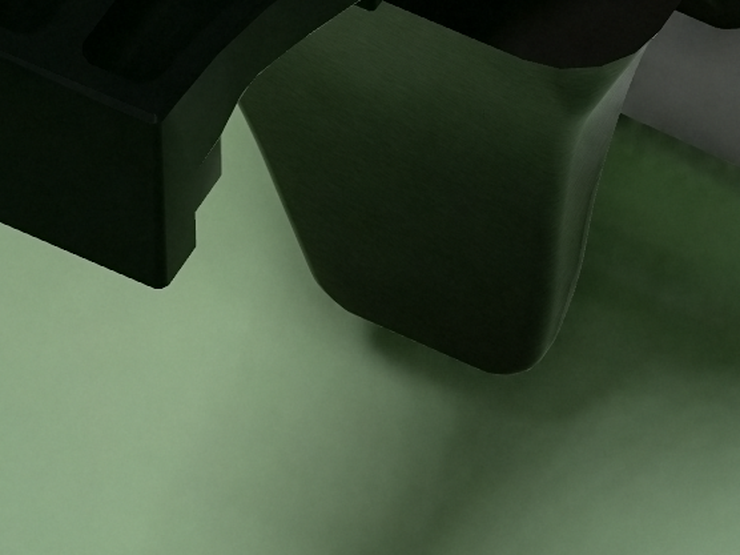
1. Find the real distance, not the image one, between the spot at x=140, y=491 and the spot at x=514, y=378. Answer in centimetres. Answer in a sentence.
The real-world distance between the spot at x=140, y=491 and the spot at x=514, y=378 is approximately 3.5 cm.
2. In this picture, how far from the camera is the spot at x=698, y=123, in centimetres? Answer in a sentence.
Measured from the camera, the spot at x=698, y=123 is 63.1 cm away.
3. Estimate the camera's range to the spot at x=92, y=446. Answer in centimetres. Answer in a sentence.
The range from the camera to the spot at x=92, y=446 is 60.4 cm.
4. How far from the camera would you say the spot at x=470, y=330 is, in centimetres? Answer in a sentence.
The scene depth at the spot at x=470, y=330 is 58.9 cm.
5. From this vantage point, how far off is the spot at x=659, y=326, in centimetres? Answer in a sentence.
The spot at x=659, y=326 has a depth from the camera of 61.4 cm.
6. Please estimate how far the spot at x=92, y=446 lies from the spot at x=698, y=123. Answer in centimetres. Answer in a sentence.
The vector from the spot at x=92, y=446 to the spot at x=698, y=123 has a length of 6.7 cm.
